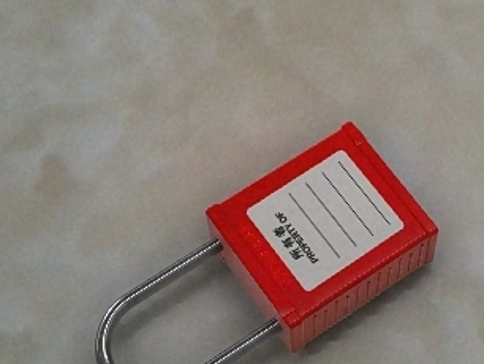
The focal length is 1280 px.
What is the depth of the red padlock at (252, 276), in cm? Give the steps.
Physical span ≈ 4.2 cm
Edges: (207, 208), (301, 349)
Apparent span = √((301 − 207)² + (349 − 208)²) = 169 px
Depth = focal length × physical span ÷ apparent span = 1280 × 4.2 ÷ 169 = 31.8 cm
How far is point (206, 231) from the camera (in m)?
0.338
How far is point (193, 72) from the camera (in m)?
0.361
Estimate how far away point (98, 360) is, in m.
0.309
